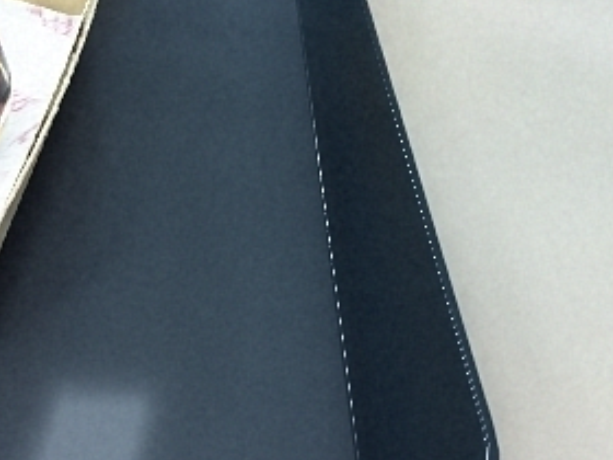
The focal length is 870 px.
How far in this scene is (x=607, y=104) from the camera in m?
0.31

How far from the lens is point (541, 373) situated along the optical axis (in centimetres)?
19.3

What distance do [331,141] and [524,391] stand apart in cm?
9.3

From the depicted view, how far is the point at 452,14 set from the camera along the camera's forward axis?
1.167 ft

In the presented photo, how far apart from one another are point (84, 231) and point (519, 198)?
0.12m

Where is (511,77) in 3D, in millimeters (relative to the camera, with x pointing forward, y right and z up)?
(314, 76, 57)

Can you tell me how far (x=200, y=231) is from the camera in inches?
8.48

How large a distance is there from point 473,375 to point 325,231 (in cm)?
7.8

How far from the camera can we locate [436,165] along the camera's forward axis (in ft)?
0.85

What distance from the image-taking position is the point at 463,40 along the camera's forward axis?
335mm

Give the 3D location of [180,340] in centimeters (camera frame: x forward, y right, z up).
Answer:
(18.7, -2.5, -2.2)

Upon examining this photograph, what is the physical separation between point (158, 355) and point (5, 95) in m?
0.07

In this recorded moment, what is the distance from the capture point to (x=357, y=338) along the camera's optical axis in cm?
18.7

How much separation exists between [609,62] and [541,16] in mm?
45

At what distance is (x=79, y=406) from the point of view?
6.74 inches

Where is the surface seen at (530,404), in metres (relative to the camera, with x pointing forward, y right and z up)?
(0.186, 0.048, -0.037)

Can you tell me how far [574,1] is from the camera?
391 mm
